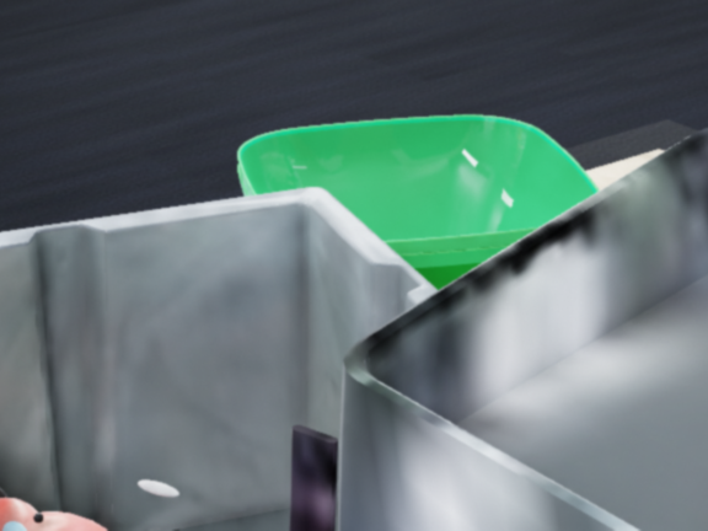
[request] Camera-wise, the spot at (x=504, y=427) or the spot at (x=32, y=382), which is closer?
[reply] the spot at (x=504, y=427)
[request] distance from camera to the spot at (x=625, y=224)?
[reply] 81.6cm
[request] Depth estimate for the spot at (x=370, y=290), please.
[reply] 106.3cm
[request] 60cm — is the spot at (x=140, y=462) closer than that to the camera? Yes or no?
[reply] no
